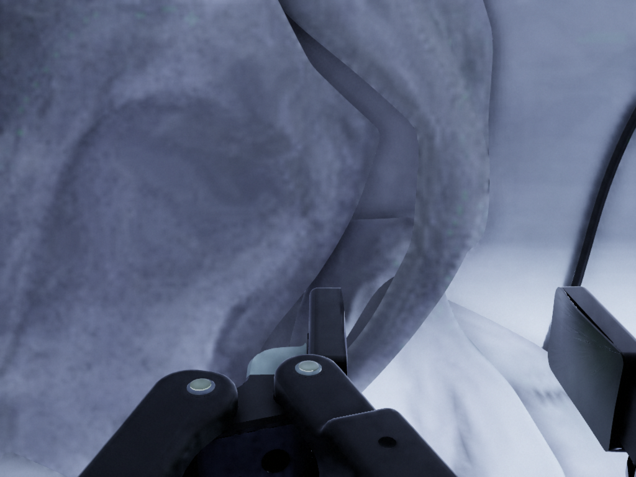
Estimate how far from the lens the surface at (620,331) is. Answer: Roughly 13.8 cm
Distance of the surface at (408,39) from the lens? Answer: Roughly 20.1 cm
Estimate, in the real 3D scene, the distance from the surface at (617,476) to the surface at (408,39). Answer: Roughly 17.7 cm
Distance from camera to the surface at (617,476): does it exceed 20 cm? Answer: Yes
What is the distance between the camera and the surface at (7,330)? Answer: Roughly 22.1 cm
Depth reading at the surface at (72,345)? Answer: Roughly 24.3 cm
